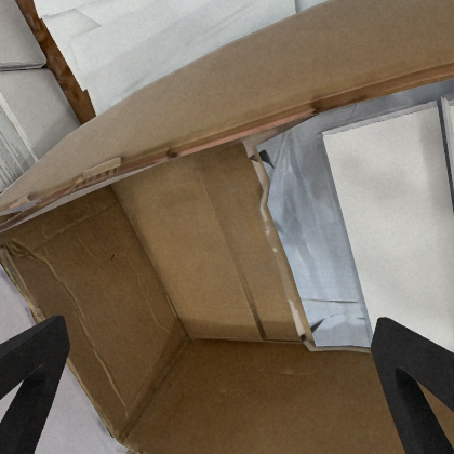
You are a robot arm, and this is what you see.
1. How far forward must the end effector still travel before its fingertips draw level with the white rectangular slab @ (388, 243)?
about 201 millimetres
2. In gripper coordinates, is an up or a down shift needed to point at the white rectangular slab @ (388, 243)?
down
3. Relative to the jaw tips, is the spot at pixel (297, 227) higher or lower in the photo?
higher
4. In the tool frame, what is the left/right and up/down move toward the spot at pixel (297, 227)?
85 millimetres right, 85 millimetres down
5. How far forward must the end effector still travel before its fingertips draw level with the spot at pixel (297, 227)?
about 243 millimetres
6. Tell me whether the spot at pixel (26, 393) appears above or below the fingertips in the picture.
below
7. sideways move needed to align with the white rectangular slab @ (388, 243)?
165 millimetres right
